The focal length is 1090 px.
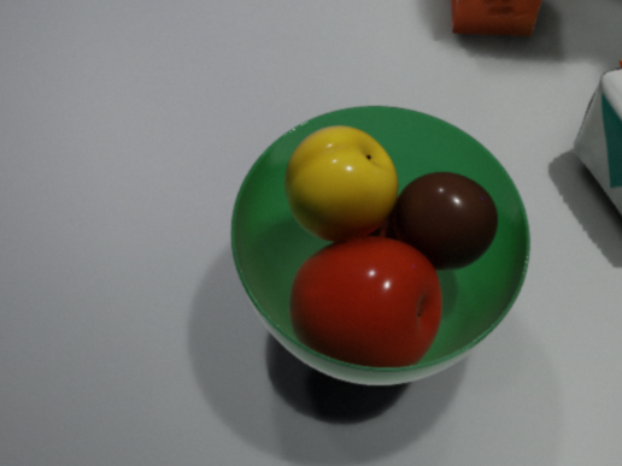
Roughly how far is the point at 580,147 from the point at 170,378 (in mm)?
278

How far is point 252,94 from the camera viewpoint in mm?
695

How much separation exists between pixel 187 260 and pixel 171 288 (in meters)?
0.020

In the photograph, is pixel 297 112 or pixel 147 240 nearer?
pixel 147 240

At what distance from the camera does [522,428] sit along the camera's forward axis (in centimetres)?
58.6

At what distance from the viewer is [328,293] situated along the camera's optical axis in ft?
1.789

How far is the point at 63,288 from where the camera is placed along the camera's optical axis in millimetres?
625

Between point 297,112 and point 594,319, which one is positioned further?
point 297,112

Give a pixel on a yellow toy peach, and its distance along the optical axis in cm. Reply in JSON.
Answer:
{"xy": [329, 178], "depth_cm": 54.6}

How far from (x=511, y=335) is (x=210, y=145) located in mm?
217

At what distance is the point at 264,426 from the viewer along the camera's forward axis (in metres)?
0.585

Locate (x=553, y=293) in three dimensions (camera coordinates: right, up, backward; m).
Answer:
(0.140, -0.035, -0.627)

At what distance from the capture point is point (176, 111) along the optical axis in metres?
0.688

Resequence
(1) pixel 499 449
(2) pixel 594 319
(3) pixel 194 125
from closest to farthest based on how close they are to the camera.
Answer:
(1) pixel 499 449 < (2) pixel 594 319 < (3) pixel 194 125

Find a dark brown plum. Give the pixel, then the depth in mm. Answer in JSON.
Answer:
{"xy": [458, 240], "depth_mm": 558}

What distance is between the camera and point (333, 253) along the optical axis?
56.0 centimetres

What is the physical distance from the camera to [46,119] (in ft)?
2.242

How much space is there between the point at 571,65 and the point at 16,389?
0.400 metres

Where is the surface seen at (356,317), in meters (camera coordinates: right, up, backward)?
(0.022, -0.042, -0.537)
